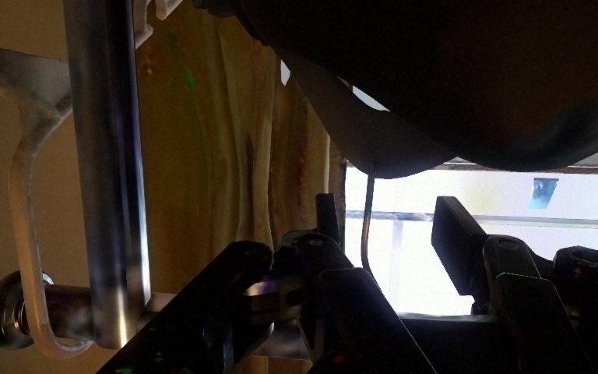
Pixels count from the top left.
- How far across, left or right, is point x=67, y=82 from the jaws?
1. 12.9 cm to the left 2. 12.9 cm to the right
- 1
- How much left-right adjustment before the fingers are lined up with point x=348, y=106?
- 1.4 cm to the left
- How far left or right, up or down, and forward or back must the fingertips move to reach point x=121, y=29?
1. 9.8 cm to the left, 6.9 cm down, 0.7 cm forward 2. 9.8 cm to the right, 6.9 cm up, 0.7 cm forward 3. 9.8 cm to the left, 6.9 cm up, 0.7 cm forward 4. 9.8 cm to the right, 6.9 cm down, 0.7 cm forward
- 3
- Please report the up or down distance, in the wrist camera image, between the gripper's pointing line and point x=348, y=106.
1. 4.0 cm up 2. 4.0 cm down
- 1
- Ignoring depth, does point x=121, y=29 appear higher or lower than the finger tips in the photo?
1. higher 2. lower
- 1
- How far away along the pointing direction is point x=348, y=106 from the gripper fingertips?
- 1.8 cm
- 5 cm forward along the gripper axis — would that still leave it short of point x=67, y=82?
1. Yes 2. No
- 2
